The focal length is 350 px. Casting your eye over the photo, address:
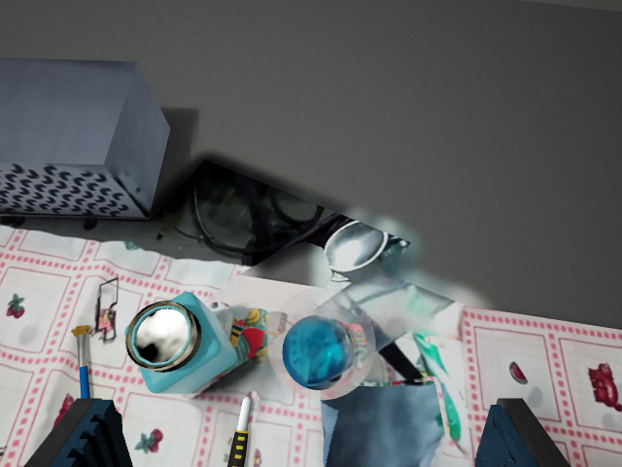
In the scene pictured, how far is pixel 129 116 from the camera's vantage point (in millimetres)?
322

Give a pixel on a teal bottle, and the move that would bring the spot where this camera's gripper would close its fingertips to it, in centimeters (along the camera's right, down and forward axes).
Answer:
(211, 343), offset (-6.6, 2.5, 15.2)

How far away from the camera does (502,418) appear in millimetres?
79

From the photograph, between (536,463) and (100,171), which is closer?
(536,463)

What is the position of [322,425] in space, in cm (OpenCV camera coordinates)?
(0.9, 15.7, 28.5)

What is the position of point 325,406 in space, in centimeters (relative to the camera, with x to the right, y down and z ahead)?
(1.2, 14.3, 29.0)

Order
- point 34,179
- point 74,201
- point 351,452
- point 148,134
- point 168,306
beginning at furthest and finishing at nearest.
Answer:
point 148,134 > point 74,201 > point 34,179 > point 351,452 > point 168,306

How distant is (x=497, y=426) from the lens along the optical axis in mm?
80

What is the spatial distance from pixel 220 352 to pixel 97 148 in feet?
0.644

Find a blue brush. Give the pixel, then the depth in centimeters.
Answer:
(82, 330), 31.1 centimeters

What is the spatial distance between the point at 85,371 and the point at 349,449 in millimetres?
229

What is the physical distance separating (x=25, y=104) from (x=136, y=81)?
0.094m

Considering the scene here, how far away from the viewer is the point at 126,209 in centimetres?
35.1

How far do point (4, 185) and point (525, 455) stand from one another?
1.344 feet

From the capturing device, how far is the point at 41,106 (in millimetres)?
308

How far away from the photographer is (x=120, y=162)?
0.309m

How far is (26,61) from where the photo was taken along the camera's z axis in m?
0.331

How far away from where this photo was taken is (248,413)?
0.286 m

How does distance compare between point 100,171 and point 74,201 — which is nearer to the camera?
point 100,171
